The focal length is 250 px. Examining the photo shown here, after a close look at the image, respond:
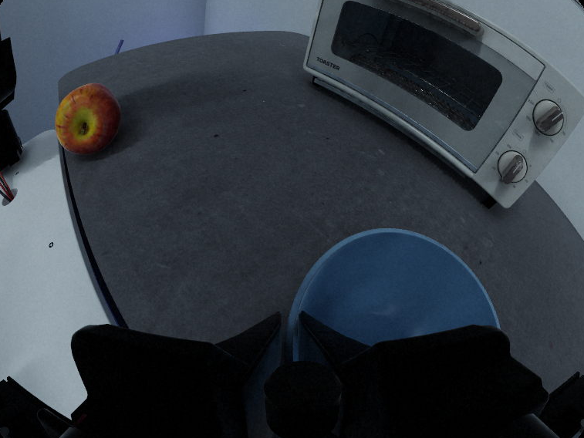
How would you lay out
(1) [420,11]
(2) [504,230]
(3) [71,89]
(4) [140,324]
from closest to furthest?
(4) [140,324]
(1) [420,11]
(2) [504,230]
(3) [71,89]

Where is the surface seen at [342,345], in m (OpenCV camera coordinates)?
(0.014, 0.035, 0.063)

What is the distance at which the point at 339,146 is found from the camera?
0.26 meters

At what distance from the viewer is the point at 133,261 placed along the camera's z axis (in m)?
0.14

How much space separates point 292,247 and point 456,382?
0.15m

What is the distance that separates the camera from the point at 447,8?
0.484 feet

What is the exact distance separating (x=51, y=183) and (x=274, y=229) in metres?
0.23

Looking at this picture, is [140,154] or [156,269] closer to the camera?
[156,269]

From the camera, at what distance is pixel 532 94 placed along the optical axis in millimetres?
146

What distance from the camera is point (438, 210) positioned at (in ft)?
0.77

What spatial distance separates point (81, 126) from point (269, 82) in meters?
0.28

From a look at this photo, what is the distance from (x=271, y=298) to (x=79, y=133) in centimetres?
22.3

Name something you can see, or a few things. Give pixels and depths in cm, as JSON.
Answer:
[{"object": "apple", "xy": [83, 121], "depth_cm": 16.0}, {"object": "toaster oven", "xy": [454, 64], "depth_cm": 19.7}]

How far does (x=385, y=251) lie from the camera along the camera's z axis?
0.13m

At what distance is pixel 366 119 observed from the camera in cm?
32.6

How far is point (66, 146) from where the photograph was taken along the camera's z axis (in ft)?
0.52

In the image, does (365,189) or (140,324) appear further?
(365,189)

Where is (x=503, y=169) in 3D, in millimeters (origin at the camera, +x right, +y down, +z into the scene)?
(242, -57, 209)
